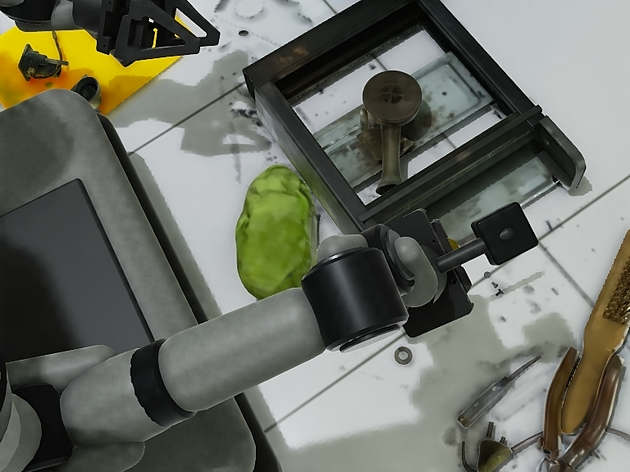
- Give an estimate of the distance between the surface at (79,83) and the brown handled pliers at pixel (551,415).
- Looks like 71.4 cm.
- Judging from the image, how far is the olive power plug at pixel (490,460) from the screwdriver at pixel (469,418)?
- My estimate is 4.9 cm.
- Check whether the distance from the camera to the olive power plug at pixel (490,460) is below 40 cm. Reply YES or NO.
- NO
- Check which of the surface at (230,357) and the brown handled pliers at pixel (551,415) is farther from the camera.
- The brown handled pliers at pixel (551,415) is further away.
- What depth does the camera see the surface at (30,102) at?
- About 88.9 cm.
